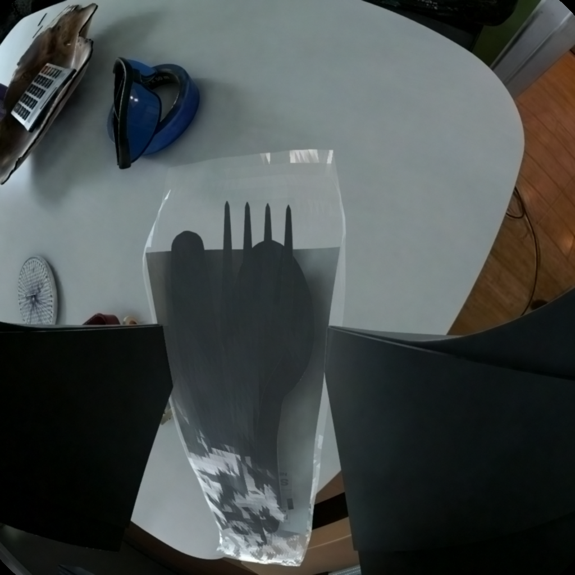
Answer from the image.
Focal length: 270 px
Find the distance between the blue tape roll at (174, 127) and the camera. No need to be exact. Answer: 0.20 meters
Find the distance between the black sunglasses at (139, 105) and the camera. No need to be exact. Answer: 0.16 meters
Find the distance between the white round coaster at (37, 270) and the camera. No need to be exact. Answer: 0.23 meters
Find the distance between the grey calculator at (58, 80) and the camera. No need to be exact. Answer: 0.19 meters
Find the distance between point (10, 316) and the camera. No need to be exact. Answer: 0.26 meters
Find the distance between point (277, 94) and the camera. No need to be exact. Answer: 0.20 meters
